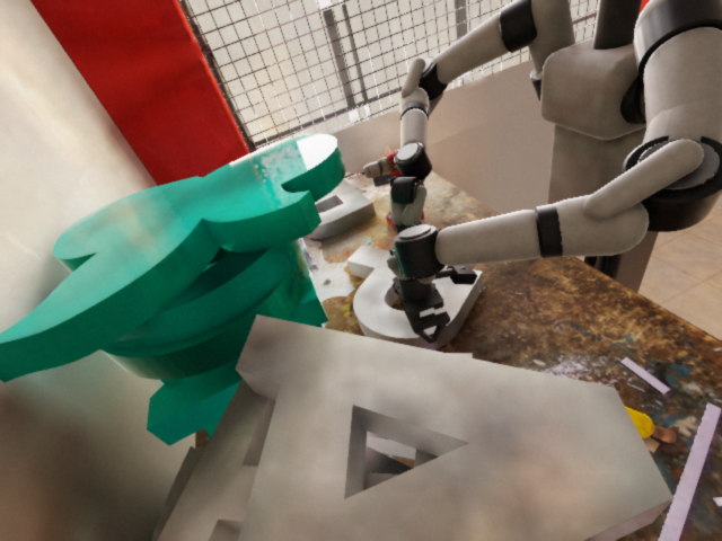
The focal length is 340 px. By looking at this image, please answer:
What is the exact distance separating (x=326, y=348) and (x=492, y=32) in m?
0.743

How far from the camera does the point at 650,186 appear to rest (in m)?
0.341

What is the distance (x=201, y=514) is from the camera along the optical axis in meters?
0.314

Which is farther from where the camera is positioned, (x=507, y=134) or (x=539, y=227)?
(x=507, y=134)

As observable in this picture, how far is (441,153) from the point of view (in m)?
1.491

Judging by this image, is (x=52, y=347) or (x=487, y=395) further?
(x=52, y=347)

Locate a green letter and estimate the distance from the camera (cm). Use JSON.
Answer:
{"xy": [209, 352], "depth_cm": 43.5}

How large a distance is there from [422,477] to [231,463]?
7.98 inches

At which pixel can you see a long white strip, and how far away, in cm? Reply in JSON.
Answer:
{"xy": [692, 478], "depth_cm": 44.1}

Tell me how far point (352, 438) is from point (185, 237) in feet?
1.031

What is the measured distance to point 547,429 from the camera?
9.78 inches

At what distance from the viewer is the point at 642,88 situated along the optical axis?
54.7 cm

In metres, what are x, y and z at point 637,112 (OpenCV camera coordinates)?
(0.452, -0.258, 0.562)

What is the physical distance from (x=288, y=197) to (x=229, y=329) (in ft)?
0.598

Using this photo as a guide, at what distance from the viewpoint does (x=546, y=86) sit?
0.688m

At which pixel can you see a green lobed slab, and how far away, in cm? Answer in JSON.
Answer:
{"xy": [69, 326], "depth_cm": 35.6}

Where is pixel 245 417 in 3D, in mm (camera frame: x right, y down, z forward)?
(-127, 162, 379)

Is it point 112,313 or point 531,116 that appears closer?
point 112,313

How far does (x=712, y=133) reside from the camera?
13.98 inches

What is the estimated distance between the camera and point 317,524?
0.241 m
